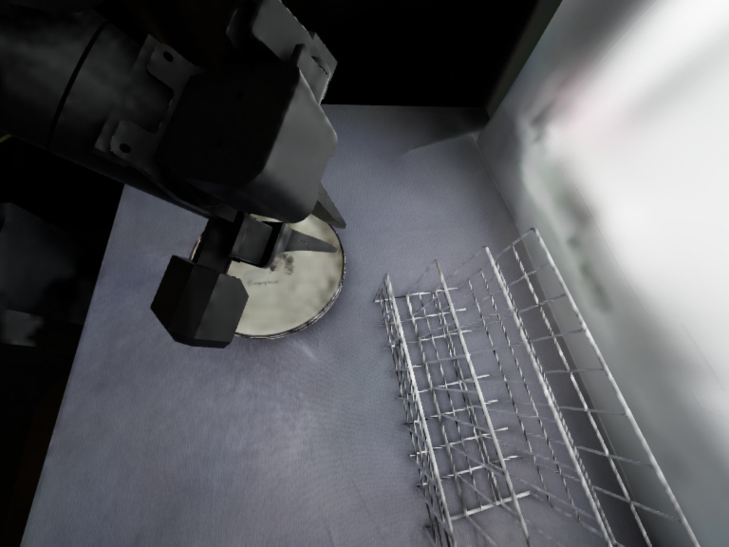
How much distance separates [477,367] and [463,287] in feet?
0.350

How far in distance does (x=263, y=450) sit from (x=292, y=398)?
0.180 feet

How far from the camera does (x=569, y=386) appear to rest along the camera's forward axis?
1.056 feet

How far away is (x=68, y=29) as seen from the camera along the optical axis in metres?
0.083

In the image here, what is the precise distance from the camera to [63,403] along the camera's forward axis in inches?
10.37

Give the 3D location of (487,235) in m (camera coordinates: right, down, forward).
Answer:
(0.192, -0.060, 0.398)

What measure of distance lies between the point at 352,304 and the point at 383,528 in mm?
229

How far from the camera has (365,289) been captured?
0.344 metres

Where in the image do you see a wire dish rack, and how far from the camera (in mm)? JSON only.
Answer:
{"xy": [422, 419], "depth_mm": 203}

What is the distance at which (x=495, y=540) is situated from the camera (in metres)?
0.257

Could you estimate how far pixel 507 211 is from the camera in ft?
1.378

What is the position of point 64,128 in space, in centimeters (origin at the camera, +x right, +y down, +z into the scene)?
(-10.7, -5.2, 9.1)

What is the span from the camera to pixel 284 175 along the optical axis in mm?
88

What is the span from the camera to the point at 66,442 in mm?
252

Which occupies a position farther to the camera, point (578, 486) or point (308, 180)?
point (578, 486)

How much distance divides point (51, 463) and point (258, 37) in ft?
1.328

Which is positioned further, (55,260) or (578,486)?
(55,260)

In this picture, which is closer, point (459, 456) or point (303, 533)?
point (303, 533)
